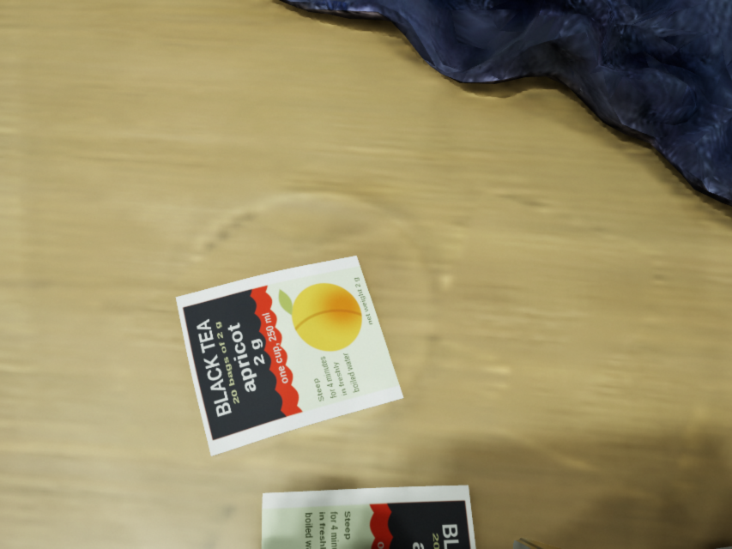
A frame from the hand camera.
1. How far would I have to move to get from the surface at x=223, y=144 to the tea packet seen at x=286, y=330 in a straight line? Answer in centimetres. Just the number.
8.7
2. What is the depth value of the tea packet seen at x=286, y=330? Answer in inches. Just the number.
8.5
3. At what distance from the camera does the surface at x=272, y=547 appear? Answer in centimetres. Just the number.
18.6
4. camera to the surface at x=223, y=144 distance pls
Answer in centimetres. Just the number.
25.5
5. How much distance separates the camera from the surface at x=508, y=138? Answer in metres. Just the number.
0.256
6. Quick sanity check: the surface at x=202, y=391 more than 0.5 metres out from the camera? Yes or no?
No
